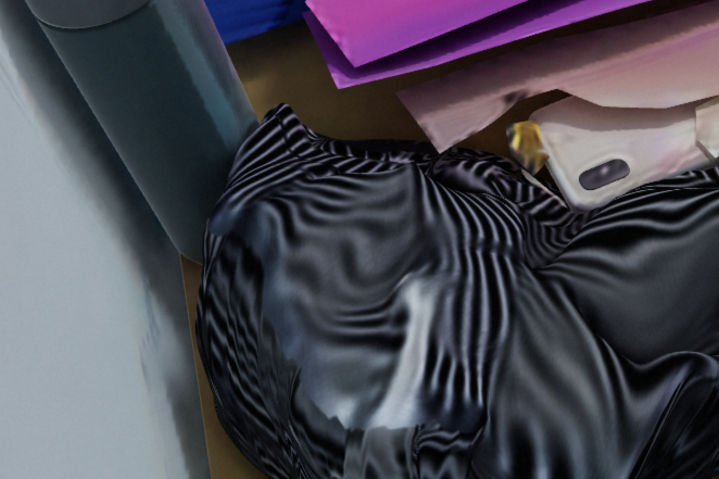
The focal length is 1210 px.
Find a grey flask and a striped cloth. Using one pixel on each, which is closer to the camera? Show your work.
Grey flask: pixel (147, 58), depth ≈ 50.5 cm
Striped cloth: pixel (695, 356), depth ≈ 45.2 cm
Comparison: 45.2 < 50.5
Closer: striped cloth
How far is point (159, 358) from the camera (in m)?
0.538
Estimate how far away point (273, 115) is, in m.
0.615
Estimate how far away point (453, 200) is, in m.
0.534
